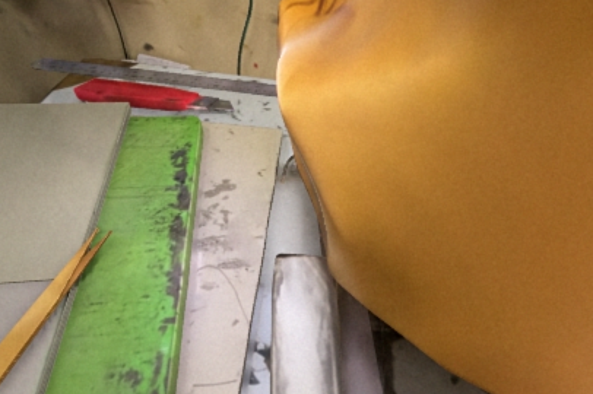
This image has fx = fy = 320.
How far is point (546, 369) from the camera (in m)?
0.108
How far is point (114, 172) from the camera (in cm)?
27.0
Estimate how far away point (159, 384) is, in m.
0.180
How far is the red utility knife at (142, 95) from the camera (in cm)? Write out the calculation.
Physical size ≈ 17.0 cm
Endpoints: (73, 88), (232, 105)
Size in pixels = √((232 − 73)² + (105 − 88)²) = 160 px
Depth = focal length × physical size / size in pixels = 320 × 17.0 / 160 = 34.0 cm
